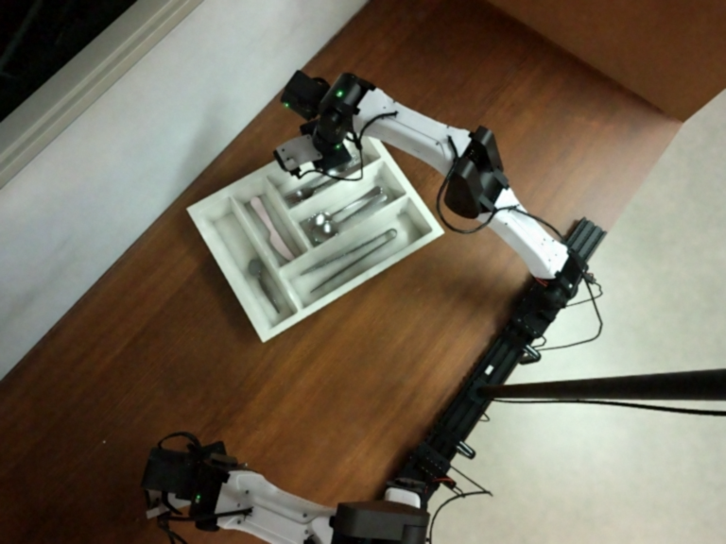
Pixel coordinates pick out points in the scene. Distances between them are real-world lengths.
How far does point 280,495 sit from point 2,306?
631 mm

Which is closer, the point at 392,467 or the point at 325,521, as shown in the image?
the point at 325,521

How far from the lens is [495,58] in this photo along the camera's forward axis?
1200mm

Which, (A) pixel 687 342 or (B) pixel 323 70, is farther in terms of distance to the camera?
(A) pixel 687 342

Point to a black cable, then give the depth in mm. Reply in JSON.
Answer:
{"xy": [721, 414], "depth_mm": 366}

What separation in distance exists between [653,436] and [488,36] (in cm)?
142.8

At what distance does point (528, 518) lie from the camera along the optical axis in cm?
161.3

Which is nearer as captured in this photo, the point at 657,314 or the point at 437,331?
the point at 437,331

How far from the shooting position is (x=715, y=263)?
1.855 m

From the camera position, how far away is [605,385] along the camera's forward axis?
498 mm

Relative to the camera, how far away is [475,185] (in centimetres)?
73.8

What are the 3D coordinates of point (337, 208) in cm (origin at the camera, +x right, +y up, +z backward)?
(-5.6, 14.2, -108.8)

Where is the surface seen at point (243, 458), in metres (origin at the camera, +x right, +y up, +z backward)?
(-0.233, -0.363, -0.951)

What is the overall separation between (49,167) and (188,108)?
0.915ft

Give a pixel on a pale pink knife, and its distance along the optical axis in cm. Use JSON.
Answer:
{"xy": [285, 251], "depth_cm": 104.8}

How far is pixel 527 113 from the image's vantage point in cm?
116.1

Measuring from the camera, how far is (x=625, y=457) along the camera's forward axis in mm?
1668

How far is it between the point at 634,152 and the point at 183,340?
1096mm

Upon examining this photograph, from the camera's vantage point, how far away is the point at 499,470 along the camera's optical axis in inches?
64.92
